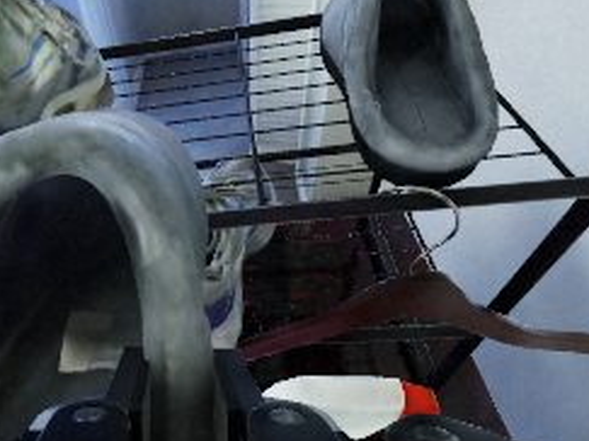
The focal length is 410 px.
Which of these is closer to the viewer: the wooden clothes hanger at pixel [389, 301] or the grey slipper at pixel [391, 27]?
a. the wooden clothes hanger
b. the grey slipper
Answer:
a.
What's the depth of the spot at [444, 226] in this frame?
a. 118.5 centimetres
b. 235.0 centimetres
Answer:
a.
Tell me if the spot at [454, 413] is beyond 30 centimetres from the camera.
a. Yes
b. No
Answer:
a.
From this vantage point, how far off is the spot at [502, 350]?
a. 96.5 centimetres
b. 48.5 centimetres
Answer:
a.
